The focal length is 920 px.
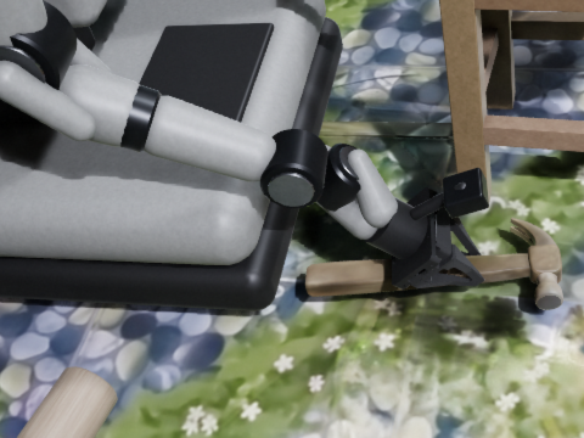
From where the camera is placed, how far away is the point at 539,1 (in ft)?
2.936

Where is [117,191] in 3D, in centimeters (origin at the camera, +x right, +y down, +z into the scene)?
(-19.3, -3.0, 102.7)

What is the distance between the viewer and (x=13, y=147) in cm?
111.5

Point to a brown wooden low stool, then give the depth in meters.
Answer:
(479, 60), 0.983 meters

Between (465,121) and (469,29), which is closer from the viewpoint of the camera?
(469,29)

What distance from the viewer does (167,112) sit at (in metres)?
0.889

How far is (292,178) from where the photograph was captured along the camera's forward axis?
90.2cm

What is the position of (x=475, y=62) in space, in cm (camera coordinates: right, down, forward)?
(19.5, -16.7, 97.5)

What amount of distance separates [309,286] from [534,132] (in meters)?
0.307

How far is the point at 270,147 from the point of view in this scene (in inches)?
35.92

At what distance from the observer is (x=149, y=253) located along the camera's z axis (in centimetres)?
102.0

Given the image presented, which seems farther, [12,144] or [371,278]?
[12,144]

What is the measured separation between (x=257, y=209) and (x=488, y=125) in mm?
281

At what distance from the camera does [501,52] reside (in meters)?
1.181

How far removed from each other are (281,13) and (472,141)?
30.9 cm

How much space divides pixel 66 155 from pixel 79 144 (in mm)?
21

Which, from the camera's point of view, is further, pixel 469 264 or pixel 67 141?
pixel 67 141

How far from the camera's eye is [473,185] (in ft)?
3.022
